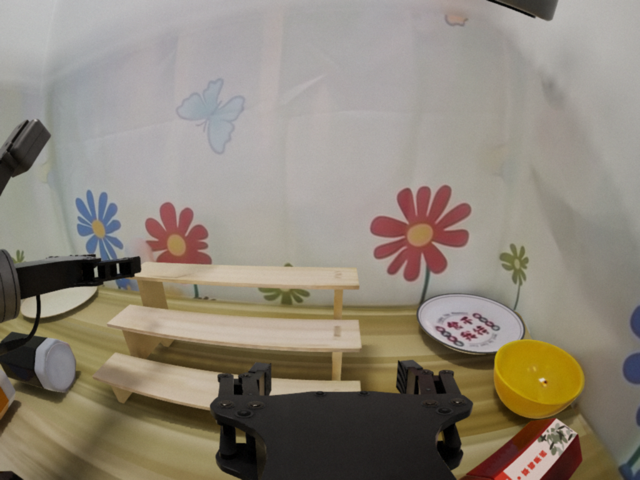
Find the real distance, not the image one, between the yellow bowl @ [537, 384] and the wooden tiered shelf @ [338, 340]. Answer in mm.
Approx. 274mm.
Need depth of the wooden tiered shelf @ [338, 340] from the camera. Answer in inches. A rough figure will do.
Approx. 11in.
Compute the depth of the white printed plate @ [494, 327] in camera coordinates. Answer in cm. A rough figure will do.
Approx. 40cm.
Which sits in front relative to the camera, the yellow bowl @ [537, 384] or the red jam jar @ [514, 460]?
The red jam jar.
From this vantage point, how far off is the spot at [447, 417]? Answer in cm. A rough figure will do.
Approx. 7cm.
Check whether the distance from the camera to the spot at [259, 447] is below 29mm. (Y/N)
N.
